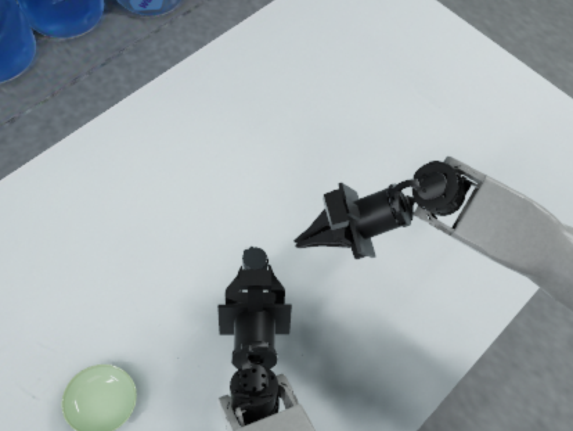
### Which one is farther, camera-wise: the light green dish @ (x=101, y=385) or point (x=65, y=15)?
point (x=65, y=15)

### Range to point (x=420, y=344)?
about 1008 millimeters

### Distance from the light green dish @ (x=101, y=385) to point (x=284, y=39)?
about 737 millimeters

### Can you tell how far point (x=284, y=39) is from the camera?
about 1309 millimeters

